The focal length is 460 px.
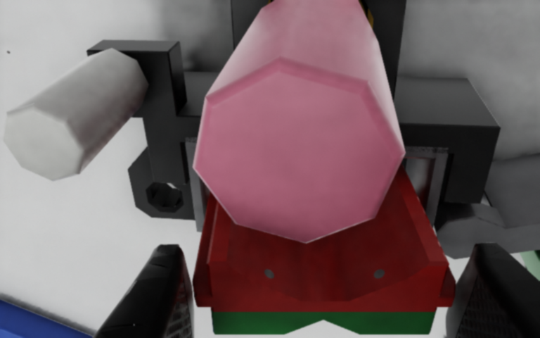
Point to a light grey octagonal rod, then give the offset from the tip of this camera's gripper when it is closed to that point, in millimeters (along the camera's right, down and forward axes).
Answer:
(104, 92), offset (-39, -35, -10)

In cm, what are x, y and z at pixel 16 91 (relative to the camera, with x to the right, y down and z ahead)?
(-7.4, -2.3, 13.5)

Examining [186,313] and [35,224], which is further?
[35,224]

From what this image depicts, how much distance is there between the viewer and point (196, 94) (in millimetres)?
110

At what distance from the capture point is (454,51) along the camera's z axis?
0.370 ft

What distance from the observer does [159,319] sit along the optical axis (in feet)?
0.209

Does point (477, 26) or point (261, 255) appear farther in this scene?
point (477, 26)

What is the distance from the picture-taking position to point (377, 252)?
0.292ft

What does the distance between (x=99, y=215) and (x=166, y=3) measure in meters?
0.077

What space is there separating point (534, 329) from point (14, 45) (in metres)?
0.137

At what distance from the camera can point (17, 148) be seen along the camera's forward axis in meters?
0.072

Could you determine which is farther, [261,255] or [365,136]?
[261,255]

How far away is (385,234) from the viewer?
0.092 metres

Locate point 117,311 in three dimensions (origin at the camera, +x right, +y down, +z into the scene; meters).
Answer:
(-0.022, 0.020, 0.065)

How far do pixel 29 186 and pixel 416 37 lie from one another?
128mm

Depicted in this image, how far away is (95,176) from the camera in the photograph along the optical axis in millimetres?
147

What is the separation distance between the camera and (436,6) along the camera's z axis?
0.108m

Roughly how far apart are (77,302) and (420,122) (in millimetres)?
151
